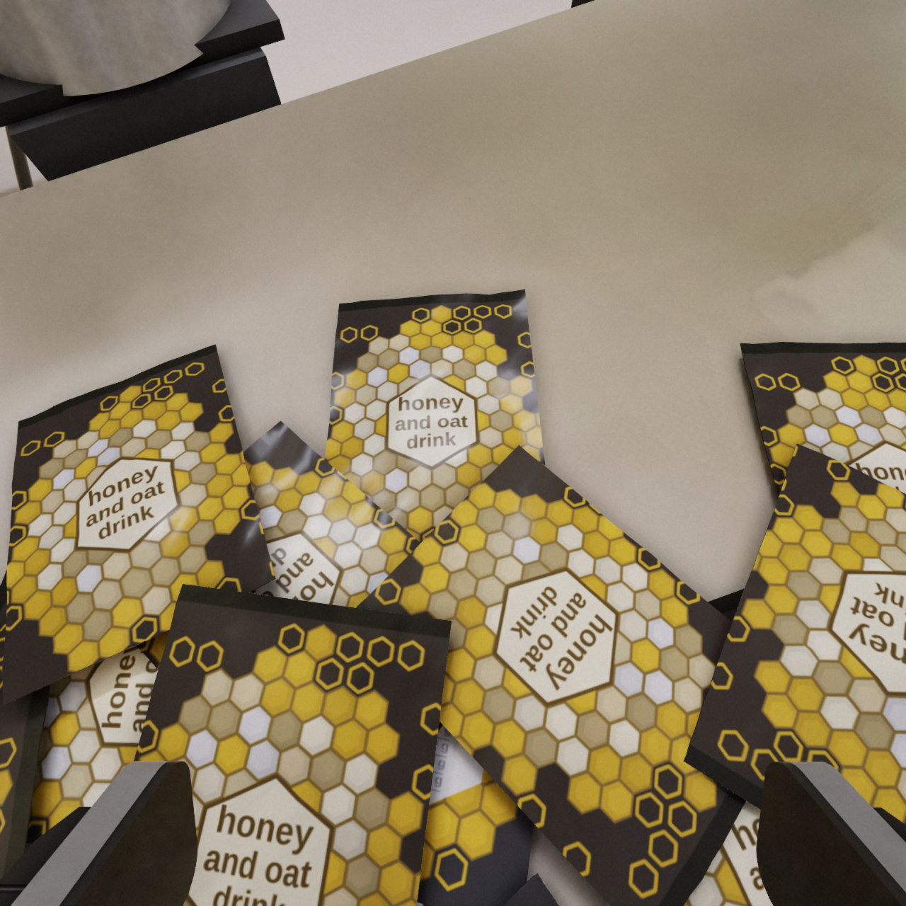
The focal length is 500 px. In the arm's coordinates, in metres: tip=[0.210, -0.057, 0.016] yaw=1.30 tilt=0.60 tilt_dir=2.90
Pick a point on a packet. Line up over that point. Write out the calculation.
Packet: pixel (121, 465)
Where the gripper would land: (472, 743)
Error right in the image ≈ -0.113 m
Error up in the image ≈ 0.080 m
Image right, in the arm's axes = (cos(yaw), sin(yaw)) = (cos(1.30), sin(1.30)) = (0.267, 0.964)
Image up, in the arm's axes = (-sin(yaw), cos(yaw)) = (-0.964, 0.267)
Move = error right · image right + error up · image up = -0.113 · (0.267, 0.964) + 0.080 · (-0.964, 0.267) = (-0.107, -0.088) m
New position = tip + move = (0.210, -0.057) + (-0.107, -0.088) = (0.103, -0.145) m
Distance to move = √((-0.107)² + (-0.088)²) = 0.139 m
Already lined up (within 0.02 m)? 0.139 ≥ 0.02, so no
